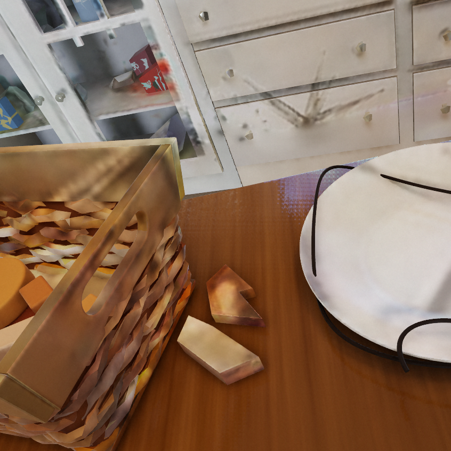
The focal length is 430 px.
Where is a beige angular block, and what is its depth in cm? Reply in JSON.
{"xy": [222, 365], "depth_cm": 29.2}
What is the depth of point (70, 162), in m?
0.325
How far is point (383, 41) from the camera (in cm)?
134.7
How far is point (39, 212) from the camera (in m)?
0.368
